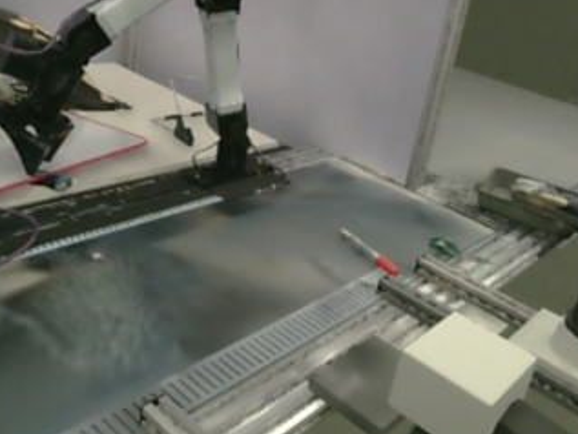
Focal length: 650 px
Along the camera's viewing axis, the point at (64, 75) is 107.2cm out.
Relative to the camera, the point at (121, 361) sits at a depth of 80.7cm.
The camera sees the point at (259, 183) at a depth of 132.5cm.
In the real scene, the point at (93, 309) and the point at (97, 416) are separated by 19.9cm, point to point.
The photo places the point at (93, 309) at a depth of 89.0cm.
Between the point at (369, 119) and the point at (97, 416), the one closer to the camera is the point at (97, 416).
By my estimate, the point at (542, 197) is 137.2cm from the camera.
